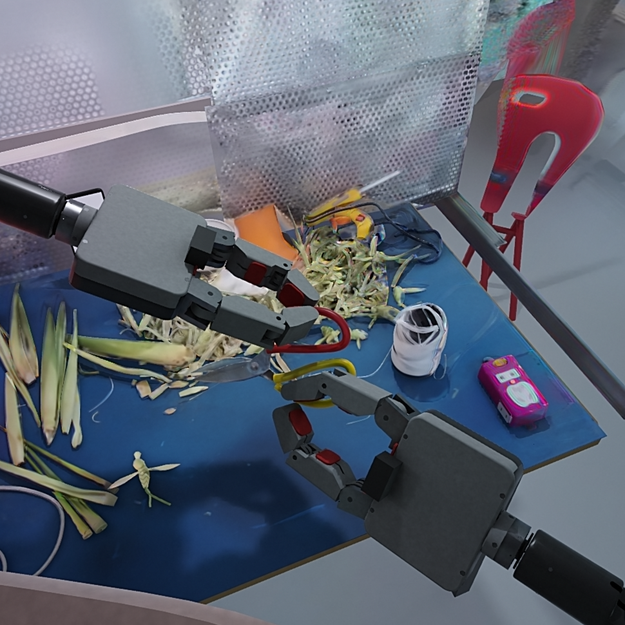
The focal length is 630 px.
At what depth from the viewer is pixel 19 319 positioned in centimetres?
101.1

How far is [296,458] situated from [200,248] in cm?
25.4

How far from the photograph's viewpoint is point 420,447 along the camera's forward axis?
0.62 metres

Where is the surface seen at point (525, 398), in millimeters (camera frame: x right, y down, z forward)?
(293, 118, 867)

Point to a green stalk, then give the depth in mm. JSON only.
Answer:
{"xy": [136, 351], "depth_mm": 948}

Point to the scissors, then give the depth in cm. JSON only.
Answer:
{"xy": [215, 369], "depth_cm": 77.3}

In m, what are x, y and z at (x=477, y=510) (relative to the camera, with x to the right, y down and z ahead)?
(0.156, 0.187, 0.595)

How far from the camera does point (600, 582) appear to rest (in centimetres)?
54.9

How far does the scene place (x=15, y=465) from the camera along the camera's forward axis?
831 mm

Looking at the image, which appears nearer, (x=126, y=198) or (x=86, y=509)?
(x=126, y=198)

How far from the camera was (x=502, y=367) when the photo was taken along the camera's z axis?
2.968ft

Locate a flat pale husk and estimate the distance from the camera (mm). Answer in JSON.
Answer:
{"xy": [12, 432], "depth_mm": 869}

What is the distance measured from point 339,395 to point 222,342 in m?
0.34

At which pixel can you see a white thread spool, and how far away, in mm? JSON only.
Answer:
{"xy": [421, 336], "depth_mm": 882}

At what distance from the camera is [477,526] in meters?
0.60

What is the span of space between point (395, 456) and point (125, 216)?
37.9cm

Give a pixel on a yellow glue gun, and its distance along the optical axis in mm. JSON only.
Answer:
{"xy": [355, 194], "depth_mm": 1133}

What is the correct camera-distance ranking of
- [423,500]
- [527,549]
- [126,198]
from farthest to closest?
[126,198]
[423,500]
[527,549]

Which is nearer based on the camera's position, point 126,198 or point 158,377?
point 126,198

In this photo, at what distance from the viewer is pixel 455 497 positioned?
60.6 cm

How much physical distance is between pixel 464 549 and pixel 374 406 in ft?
0.52

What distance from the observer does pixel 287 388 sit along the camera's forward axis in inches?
27.70

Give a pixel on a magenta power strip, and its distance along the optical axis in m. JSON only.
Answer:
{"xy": [529, 409], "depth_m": 0.856}
